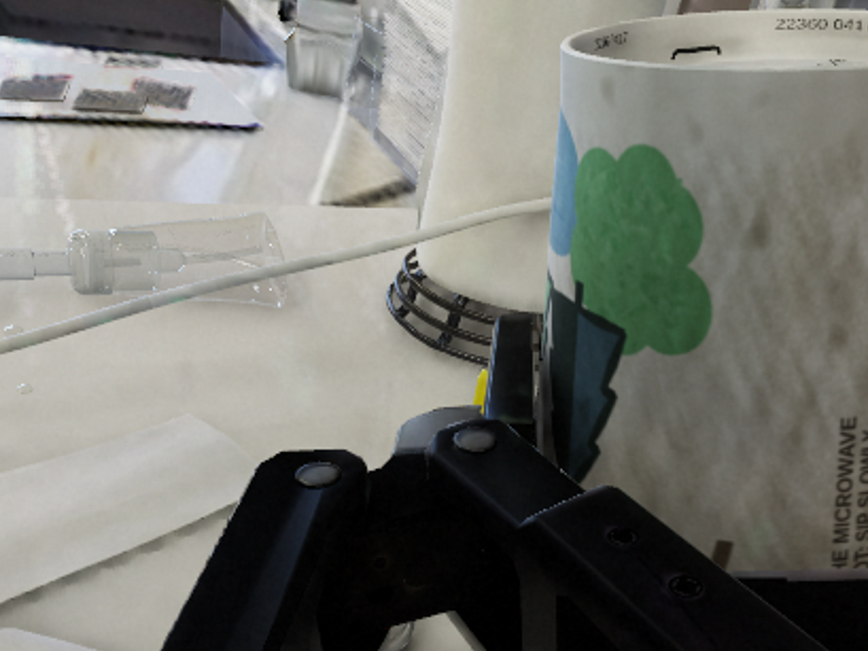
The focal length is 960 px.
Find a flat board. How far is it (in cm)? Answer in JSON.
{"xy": [98, 88], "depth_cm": 101.7}
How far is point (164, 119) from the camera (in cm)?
97.5
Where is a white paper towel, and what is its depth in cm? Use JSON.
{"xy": [7, 533], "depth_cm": 43.3}
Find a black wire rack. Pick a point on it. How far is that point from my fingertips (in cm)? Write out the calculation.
Where the fingertips would meet: at (743, 346), depth ≈ 17.0 cm
Black wire rack: at (406, 300), depth ≈ 69.4 cm
Ahead = object depth − fingertip depth = 69.4 − 17.0 = 52.4 cm
Right of the fingertips ≈ -13.9 cm
Down from the fingertips ≈ -5.8 cm
Distance = √(ahead² + right² + down²) = √(52.4² + (-13.9)² + (-5.8)²) = 54.5 cm
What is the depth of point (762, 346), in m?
0.115
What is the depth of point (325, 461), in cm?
11.5
